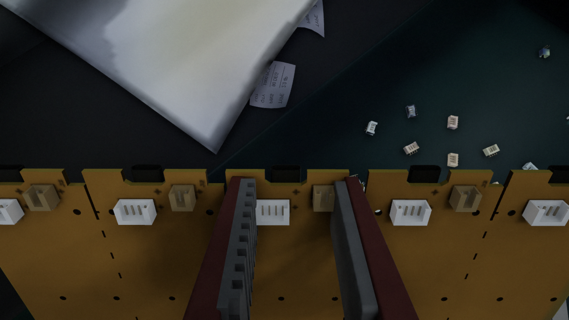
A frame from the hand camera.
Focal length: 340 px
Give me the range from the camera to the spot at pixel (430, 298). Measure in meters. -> 0.125m
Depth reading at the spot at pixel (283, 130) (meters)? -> 0.273m
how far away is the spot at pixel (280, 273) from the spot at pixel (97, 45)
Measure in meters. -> 0.269m
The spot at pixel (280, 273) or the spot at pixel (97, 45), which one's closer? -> the spot at pixel (280, 273)
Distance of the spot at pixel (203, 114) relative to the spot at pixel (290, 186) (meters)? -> 0.195m
